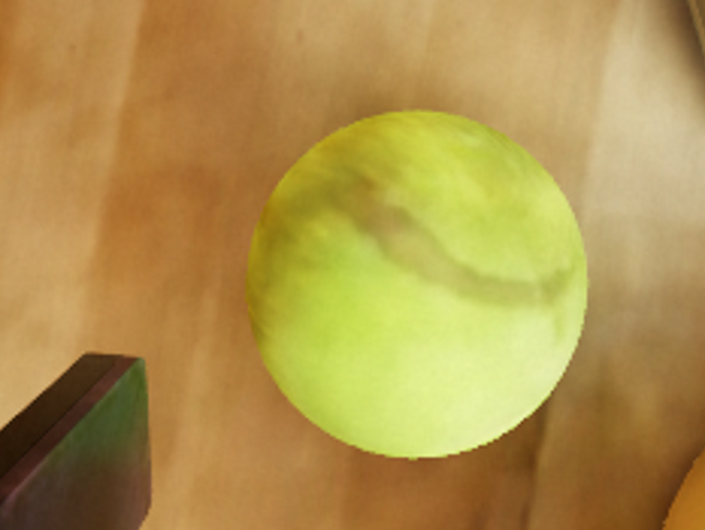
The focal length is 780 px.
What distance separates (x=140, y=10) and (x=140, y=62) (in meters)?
0.012

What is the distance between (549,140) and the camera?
0.175 m

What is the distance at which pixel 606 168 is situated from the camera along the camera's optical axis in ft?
0.570

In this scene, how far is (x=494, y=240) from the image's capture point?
0.122 m

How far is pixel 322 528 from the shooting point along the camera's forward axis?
0.628 feet

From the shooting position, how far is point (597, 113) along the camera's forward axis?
0.173 meters

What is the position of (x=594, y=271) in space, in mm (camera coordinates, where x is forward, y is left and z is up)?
(177, -56, -1)

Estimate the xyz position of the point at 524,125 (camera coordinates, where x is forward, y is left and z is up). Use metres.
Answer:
(0.176, -0.040, 0.032)

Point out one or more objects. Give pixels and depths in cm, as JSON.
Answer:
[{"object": "green tennis ball", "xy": [464, 280], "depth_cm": 12.0}]

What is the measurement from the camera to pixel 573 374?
18.0cm

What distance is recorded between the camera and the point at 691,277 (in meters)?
0.174

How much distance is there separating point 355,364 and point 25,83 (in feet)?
0.389

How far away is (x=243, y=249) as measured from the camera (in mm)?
188
